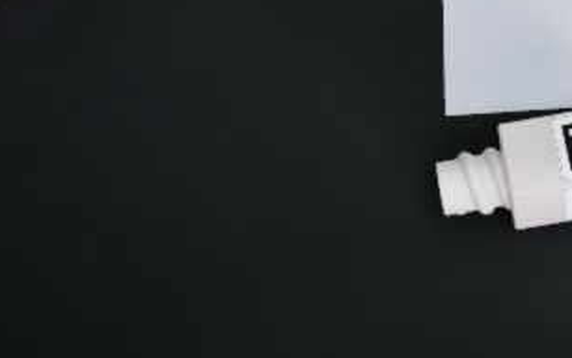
Q: For the log: distance between pixel column 241, row 200 and the white threaded block at column 571, row 157? In cm, please. A rough figure will do. Say it as you would aloud.
A: thirteen centimetres
Q: From where this photo was taken, how far away is pixel column 66, row 269? In cm, please. A rough figure will do. Say it as you would aloud.
A: fifty-three centimetres
Q: the depth at the white threaded block at column 571, row 157? In cm, please. A rough figure will do. Say it as you would aloud.
A: forty-seven centimetres
Q: Give me the range from the camera to pixel column 531, row 97. In cm, please. A rough figure will do. Say it as you would aloud.
A: fifty-two centimetres
Q: In this image, is pixel column 166, row 129 over 32 centimetres away from the camera?
A: yes
